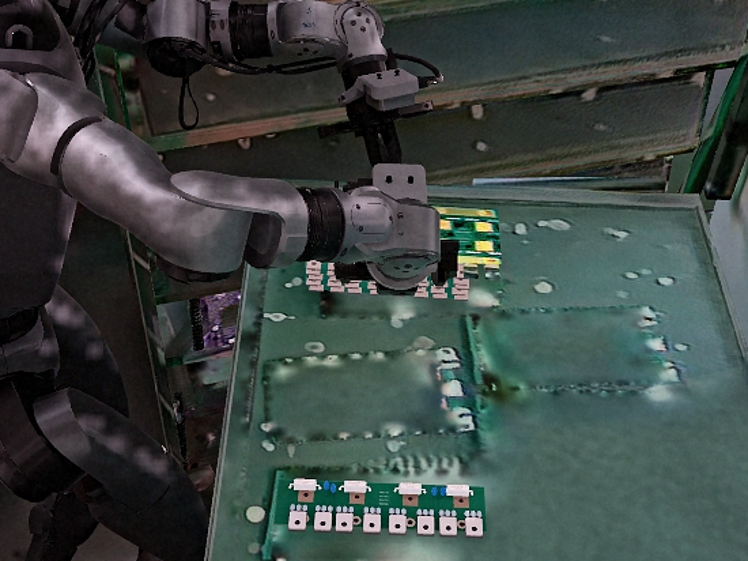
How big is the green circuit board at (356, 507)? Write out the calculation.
Real span ≈ 18.4 cm
Endpoints: (274, 504), (485, 512)
Apparent span = sqrt((485 - 274)^2 + (512 - 504)^2) = 211 px
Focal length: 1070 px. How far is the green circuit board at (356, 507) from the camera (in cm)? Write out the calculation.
Depth = focal length * real span / apparent span = 1070 * 18.4 / 211 = 93.3 cm
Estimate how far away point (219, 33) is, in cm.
112.1
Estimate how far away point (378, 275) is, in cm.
95.5
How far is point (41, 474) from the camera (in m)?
1.11
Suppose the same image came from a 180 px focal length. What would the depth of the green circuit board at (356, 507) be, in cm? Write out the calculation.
Depth = focal length * real span / apparent span = 180 * 18.4 / 211 = 15.7 cm
